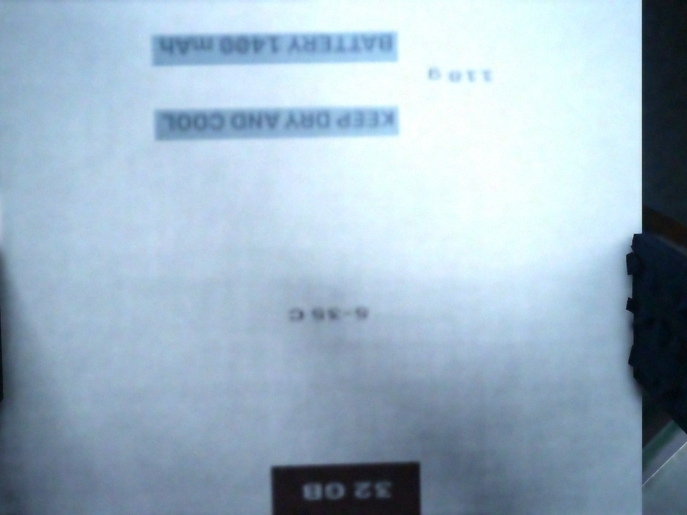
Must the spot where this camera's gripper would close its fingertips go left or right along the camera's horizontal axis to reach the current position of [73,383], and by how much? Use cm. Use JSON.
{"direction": "left", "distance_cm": 3.1}

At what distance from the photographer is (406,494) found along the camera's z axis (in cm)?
8.1

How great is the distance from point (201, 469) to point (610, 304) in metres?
0.059

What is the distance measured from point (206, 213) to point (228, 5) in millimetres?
27

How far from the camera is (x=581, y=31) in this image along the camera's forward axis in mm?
80

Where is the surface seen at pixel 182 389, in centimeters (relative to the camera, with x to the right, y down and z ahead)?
(-2.1, 1.8, 7.9)

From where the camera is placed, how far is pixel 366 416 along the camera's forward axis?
81 millimetres

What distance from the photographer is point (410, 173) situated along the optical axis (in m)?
0.080

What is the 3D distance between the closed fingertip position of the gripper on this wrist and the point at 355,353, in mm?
19

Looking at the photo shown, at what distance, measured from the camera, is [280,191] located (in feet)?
0.258

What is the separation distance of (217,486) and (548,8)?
0.077 m

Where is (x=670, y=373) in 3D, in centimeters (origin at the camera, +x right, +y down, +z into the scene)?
(4.0, 1.4, 7.4)

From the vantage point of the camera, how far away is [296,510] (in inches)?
3.17

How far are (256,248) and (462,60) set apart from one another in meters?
0.037

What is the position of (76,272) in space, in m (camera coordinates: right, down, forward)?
(-0.035, 0.002, 0.077)

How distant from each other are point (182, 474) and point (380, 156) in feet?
0.164

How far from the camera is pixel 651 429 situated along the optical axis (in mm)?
205

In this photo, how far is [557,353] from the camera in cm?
8.2

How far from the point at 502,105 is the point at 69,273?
61 mm

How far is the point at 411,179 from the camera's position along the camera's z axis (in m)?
0.080

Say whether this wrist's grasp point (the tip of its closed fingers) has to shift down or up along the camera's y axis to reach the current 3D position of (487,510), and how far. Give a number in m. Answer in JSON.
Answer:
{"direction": "down", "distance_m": 0.033}

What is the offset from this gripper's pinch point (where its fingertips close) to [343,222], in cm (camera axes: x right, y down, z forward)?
(0.4, -0.6, -1.5)
